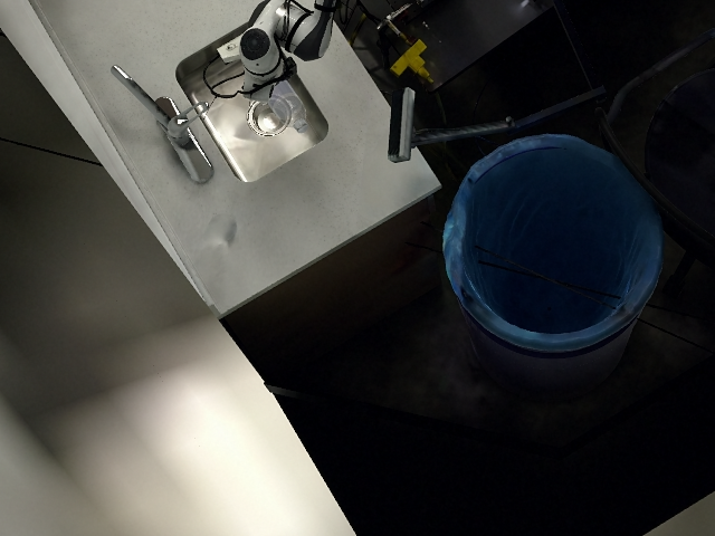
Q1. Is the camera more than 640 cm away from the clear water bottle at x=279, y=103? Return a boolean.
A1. false

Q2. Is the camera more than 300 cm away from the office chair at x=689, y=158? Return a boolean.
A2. true

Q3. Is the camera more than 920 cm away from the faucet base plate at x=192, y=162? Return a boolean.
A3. false

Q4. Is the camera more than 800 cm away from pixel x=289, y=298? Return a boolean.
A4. false

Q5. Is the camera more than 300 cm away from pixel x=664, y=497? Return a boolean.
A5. true

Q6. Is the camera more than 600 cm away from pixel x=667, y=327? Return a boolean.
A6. false

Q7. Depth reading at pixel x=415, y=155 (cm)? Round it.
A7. From where the picture was taken, pixel x=415, y=155 is about 397 cm away.

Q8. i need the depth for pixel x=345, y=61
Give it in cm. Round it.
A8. Relative to the camera, pixel x=345, y=61 sits at a depth of 405 cm.

